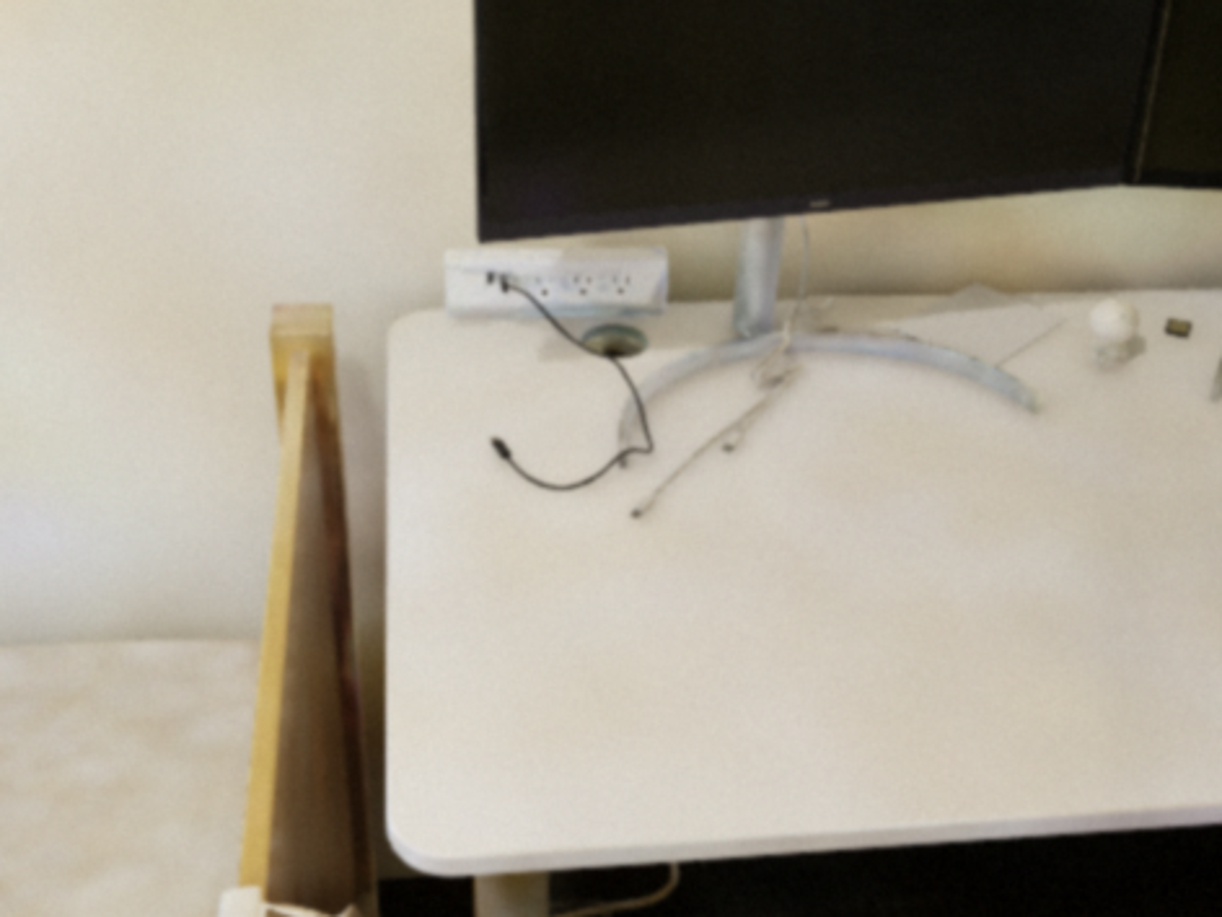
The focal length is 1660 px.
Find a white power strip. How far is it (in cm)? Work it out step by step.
Position in the image: (612, 294)
Endpoints: (445, 285), (667, 282)
Apparent size = √((667 − 445)² + (285 − 282)²) = 222 px
Actual size ≈ 22.1 cm
Depth = focal length × actual size / apparent size = 1660 × 22.1 / 222 = 165.3 cm
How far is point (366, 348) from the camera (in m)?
1.735
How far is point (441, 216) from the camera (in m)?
1.664
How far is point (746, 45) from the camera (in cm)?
136.4
